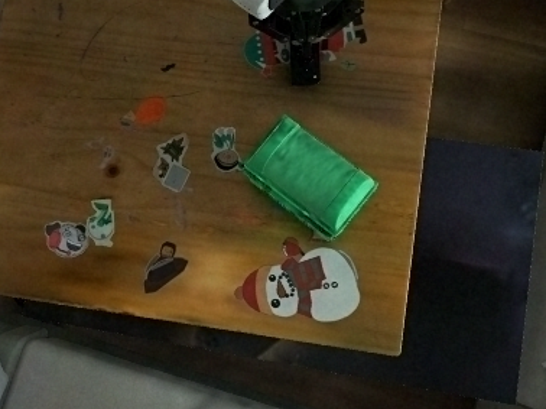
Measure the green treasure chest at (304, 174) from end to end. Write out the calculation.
Real span: about 13.0 cm
Edge pixels: (261, 141), (355, 213)
Span in the image = sqrt((355 - 261)^2 + (213 - 141)^2) = 118 px
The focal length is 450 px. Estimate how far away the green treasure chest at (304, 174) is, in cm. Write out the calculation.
Depth = focal length * real span / span in the image = 450 * 13.0 / 118 = 49.6 cm
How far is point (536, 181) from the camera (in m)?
1.07
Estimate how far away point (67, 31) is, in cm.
63.4
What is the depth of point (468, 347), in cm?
104.7
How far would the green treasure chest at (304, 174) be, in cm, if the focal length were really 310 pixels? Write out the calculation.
Depth = focal length * real span / span in the image = 310 * 13.0 / 118 = 34.2 cm
